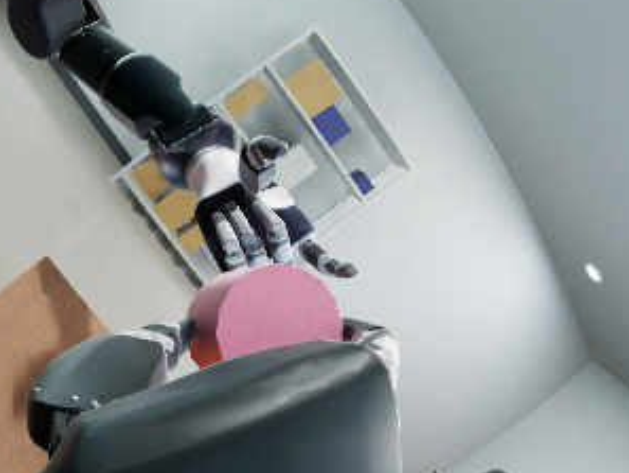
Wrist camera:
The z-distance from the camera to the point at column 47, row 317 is 41.4cm.
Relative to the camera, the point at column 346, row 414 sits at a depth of 11.1cm.
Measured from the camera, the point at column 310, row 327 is 19.2cm away.
